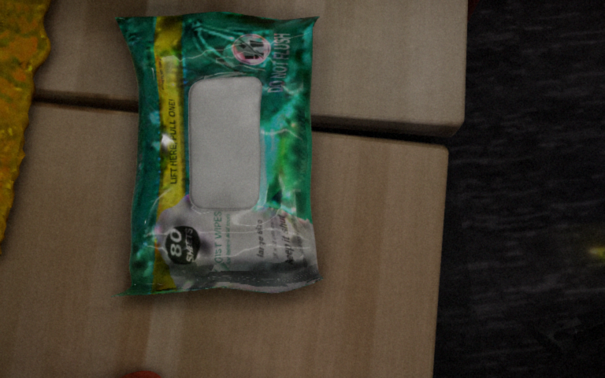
**Question:** What depth would a depth sensor at the camera report for the surface at x=379, y=140?
**Answer:** 87.4 cm.

**Question:** Tell me how far into the scene the surface at x=269, y=127 sits, measured from the camera.
**Answer:** 82.5 cm.

**Question:** Tell me the distance from the viewpoint to the surface at x=78, y=331.
**Answer:** 82.3 cm.

**Question:** Give me the range from the camera to the surface at x=157, y=288.
**Answer:** 81.8 cm.

